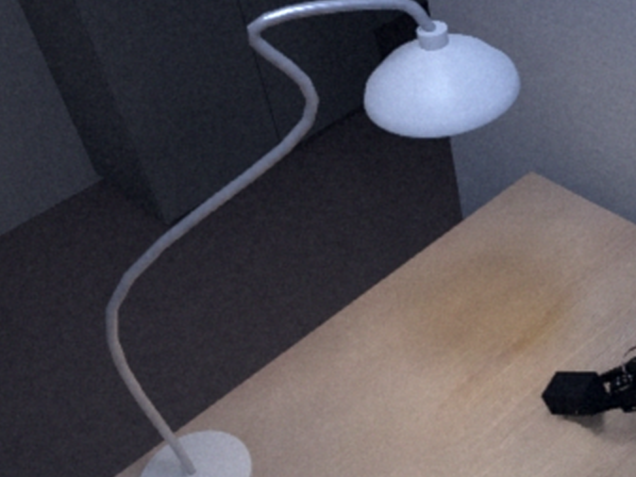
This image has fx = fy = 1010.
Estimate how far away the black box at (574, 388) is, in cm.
136.9
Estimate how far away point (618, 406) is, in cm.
131.8
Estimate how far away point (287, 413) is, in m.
1.471
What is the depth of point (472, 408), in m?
1.432
